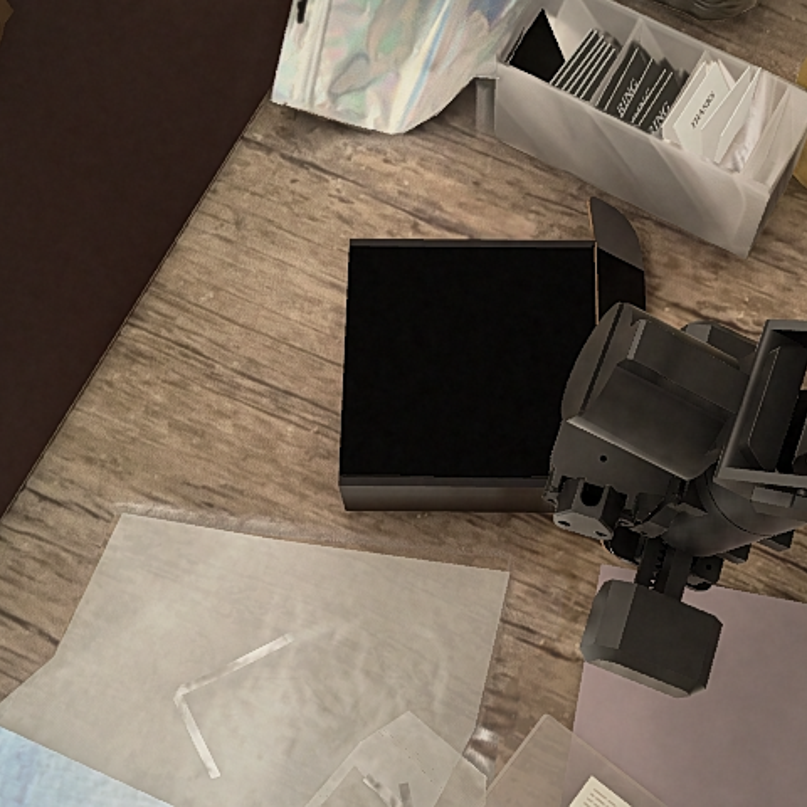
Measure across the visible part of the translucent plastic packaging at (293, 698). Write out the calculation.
True span ≈ 25.0 cm
Edges: (49, 661), (475, 726)
Apparent span = √((475 − 49)² + (726 − 661)²) = 431 px
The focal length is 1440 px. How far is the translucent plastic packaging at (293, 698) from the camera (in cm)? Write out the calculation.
Distance = focal length × true span / apparent span = 1440 × 25.0 / 431 = 83.5 cm
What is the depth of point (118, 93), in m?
0.863
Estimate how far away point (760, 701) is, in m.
0.840
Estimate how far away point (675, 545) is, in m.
0.706
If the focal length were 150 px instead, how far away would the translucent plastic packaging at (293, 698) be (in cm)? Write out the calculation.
Distance = focal length × true span / apparent span = 150 × 25.0 / 431 = 8.7 cm
